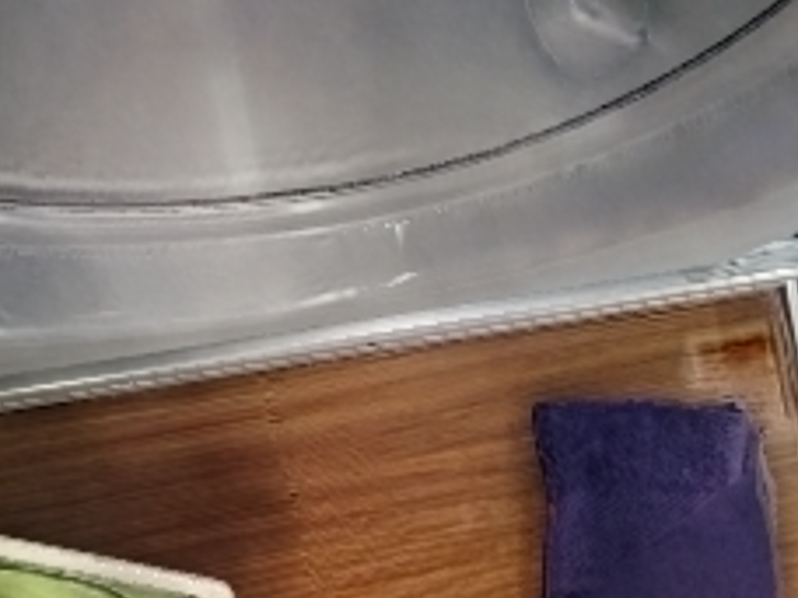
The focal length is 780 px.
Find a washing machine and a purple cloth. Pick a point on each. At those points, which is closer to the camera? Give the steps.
Washing machine: at (775, 152), depth ≈ 19.9 cm
Purple cloth: at (677, 480), depth ≈ 36.5 cm
Depths: 19.9 < 36.5
Closer: washing machine
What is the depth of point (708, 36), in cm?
19.4
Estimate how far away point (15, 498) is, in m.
0.322
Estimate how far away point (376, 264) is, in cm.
26.5
